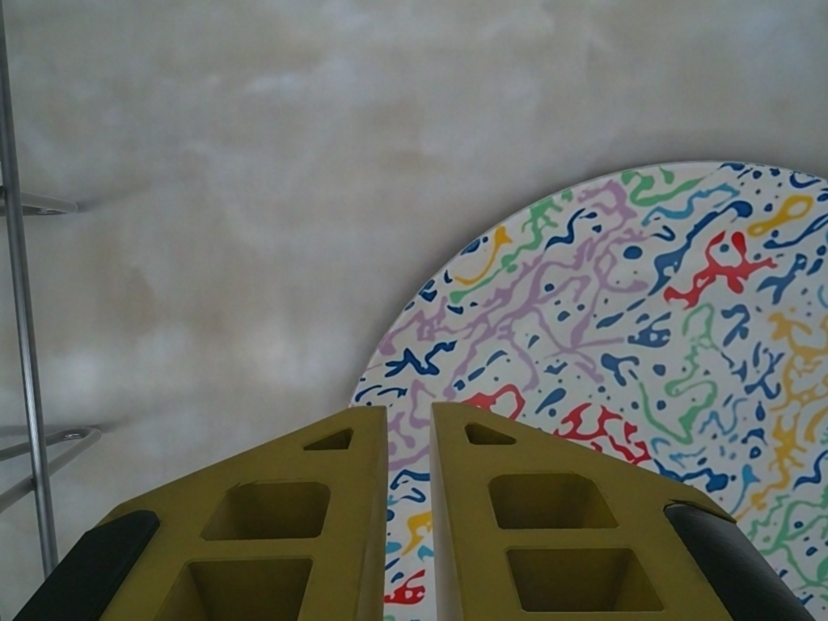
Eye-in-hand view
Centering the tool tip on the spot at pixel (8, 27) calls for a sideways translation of 5.2 inches left.
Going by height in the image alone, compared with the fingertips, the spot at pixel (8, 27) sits higher.
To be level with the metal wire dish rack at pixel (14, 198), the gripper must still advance 3.1 inches.
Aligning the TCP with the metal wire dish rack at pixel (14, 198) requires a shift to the left.
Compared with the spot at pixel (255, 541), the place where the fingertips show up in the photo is higher.
